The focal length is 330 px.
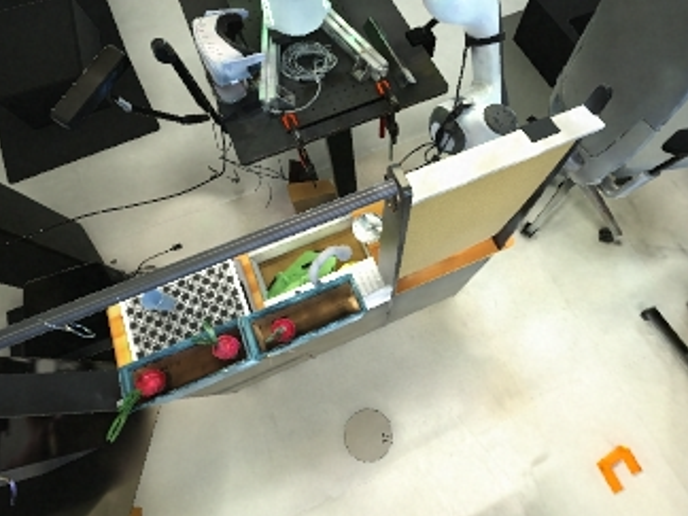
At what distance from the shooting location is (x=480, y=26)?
0.569 m

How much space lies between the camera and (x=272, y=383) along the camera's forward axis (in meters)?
1.375

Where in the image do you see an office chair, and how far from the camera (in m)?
(665, 69), 0.734 m

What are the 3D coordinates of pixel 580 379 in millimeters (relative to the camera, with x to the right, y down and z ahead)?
(1002, 514, 1247)

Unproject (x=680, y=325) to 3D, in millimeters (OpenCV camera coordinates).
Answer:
(1488, 304, 1275)

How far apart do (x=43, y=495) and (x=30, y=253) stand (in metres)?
0.925

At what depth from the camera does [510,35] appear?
76.46 inches

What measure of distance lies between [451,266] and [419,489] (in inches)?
35.94

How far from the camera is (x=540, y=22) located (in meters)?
1.703

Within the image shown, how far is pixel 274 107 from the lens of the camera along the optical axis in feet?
2.922

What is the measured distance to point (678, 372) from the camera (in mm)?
1212

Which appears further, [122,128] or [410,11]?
[410,11]

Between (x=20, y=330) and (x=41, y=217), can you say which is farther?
(x=41, y=217)

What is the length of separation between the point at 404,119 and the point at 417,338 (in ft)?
3.864

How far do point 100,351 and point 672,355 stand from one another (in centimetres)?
243.9

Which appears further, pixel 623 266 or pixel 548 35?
pixel 548 35

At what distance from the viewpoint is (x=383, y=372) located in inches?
52.83

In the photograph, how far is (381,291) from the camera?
786mm

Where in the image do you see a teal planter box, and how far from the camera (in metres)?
[183, 370], 0.762 metres
